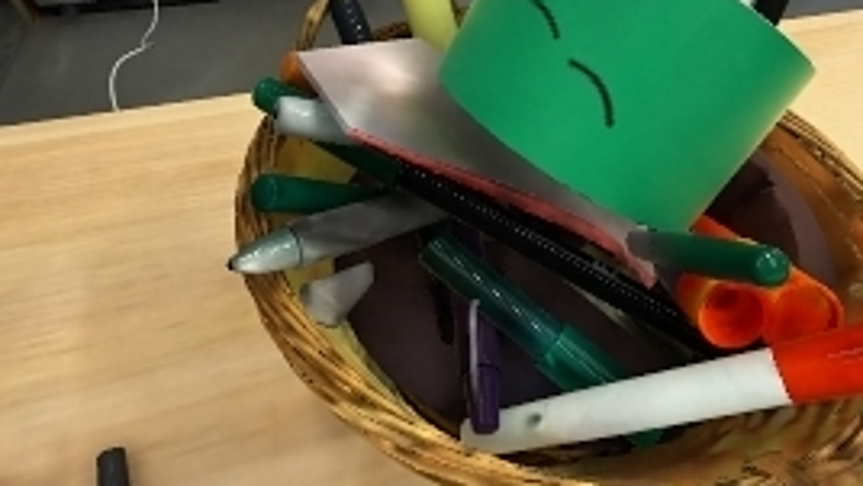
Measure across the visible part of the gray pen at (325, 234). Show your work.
Real span ≈ 4.9 cm
Edge pixels: (229, 267), (424, 202)
Span in pixels = √((424 - 229)² + (267 - 202)²) = 206 px
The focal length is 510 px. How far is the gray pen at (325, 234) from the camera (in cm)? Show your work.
Distance = focal length · real span / span in pixels = 510 · 4.9 / 206 = 12.1 cm
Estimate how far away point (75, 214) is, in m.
0.260
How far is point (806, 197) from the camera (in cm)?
16.5
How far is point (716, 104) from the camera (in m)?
0.104
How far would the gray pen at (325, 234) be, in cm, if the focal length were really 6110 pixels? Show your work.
Distance = focal length · real span / span in pixels = 6110 · 4.9 / 206 = 145.3 cm
